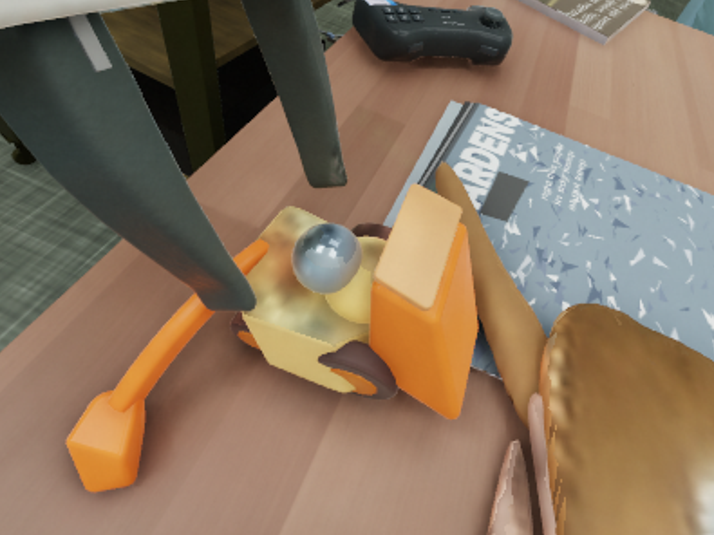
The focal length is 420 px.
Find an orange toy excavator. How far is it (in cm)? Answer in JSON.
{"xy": [306, 270], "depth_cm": 16.5}
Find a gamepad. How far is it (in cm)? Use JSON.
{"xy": [418, 24], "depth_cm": 37.7}
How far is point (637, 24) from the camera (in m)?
0.61
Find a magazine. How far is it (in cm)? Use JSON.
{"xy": [615, 8], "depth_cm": 59.4}
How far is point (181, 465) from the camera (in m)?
0.17
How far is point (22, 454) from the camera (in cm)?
16.5
